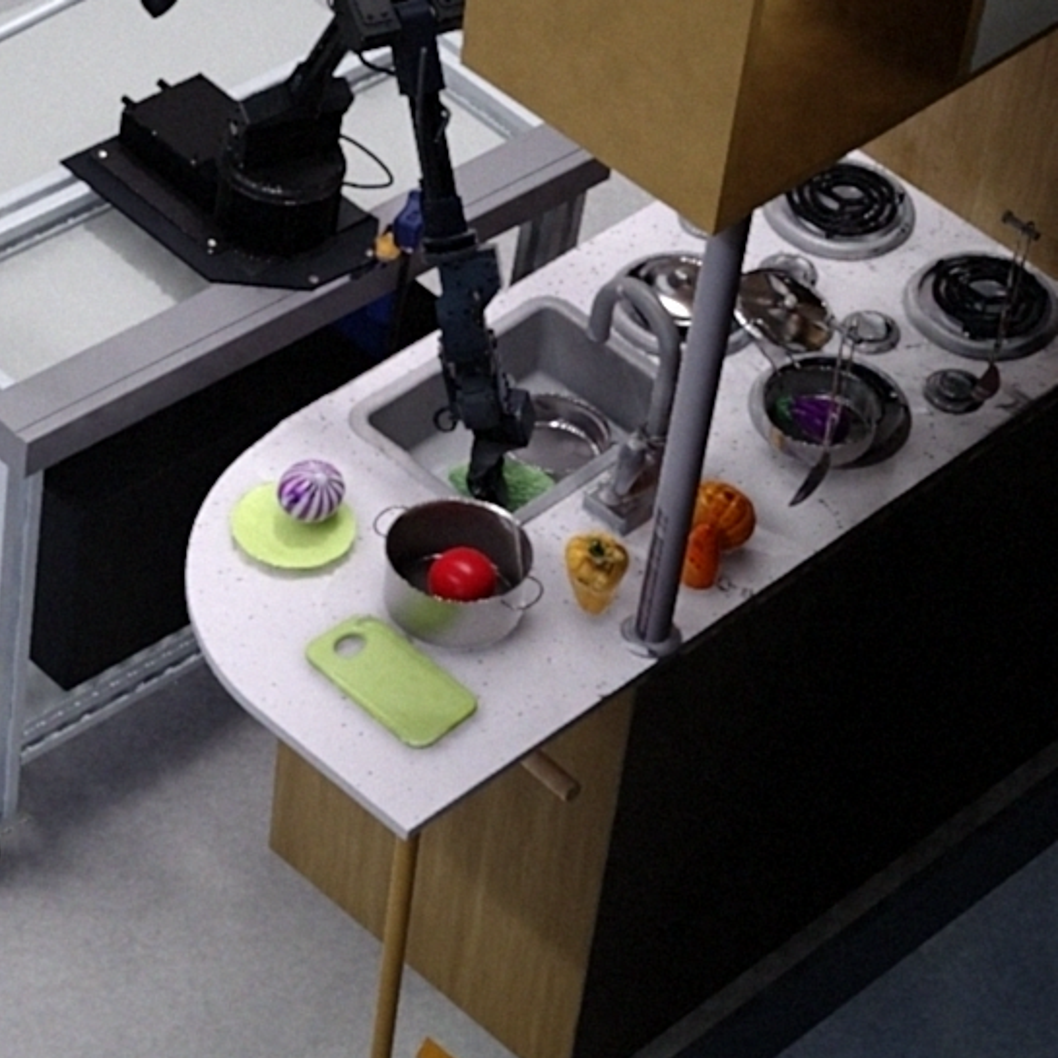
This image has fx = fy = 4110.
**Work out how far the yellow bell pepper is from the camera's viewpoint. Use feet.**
10.2 feet or so.

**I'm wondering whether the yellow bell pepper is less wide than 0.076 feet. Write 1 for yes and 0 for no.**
0

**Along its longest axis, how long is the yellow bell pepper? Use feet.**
Best guess, 0.2 feet.

